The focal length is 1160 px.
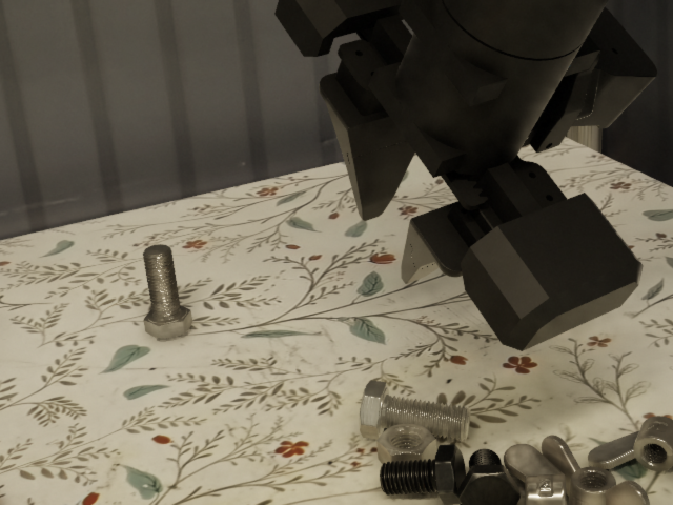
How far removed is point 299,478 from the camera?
0.513m

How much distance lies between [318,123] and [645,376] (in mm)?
399

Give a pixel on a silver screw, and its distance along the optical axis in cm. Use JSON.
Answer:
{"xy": [450, 421], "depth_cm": 52.0}

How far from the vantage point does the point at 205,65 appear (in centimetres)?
84.2

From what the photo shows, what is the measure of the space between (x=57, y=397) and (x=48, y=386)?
0.043 ft

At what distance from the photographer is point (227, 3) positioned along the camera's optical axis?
0.831 meters

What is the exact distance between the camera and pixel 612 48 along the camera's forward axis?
46.6 cm

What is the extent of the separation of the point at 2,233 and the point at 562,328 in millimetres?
510

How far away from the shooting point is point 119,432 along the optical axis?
21.97 inches

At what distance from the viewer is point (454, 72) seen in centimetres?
40.6

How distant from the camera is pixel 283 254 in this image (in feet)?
2.393

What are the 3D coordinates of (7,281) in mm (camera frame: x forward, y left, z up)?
(725, 206, -18)

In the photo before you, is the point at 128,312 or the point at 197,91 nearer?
the point at 128,312

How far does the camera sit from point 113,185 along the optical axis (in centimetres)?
84.6

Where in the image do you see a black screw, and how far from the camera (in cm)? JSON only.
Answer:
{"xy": [441, 481], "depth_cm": 47.6}

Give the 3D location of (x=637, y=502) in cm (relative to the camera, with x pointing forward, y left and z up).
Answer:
(44.6, -11.6, -9.6)

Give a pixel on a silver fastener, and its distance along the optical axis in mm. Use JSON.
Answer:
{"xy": [647, 445], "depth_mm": 501}

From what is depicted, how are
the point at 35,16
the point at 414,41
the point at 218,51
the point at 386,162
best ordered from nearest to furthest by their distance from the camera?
the point at 414,41 < the point at 386,162 < the point at 35,16 < the point at 218,51

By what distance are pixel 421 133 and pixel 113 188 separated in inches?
17.94

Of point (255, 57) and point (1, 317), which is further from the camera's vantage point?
point (255, 57)
